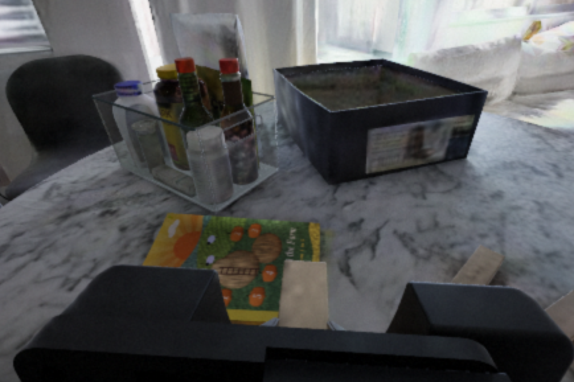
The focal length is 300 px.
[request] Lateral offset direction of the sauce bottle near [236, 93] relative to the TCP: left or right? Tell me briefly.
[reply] Left, that's it.
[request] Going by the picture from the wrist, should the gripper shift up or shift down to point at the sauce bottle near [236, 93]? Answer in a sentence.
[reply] That's a move up.
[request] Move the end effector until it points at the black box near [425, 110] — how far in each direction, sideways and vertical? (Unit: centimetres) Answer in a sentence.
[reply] Jog 17.2 centimeters to the right and 4.0 centimeters up.
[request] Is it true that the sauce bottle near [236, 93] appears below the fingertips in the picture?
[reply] No.
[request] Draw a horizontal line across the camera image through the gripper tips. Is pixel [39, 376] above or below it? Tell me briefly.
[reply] In the camera image, pixel [39, 376] is below the gripper tips.
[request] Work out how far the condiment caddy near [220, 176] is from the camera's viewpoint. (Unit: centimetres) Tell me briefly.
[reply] Approximately 39.6 centimeters.
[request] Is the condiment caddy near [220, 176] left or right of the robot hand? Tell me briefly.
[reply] Left.
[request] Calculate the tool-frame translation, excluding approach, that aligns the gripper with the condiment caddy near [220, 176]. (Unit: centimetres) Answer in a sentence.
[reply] In the gripper's own frame, pointing the fingers straight at the condiment caddy near [220, 176] calls for a shift of 11.5 centimeters to the left and 2.9 centimeters down.
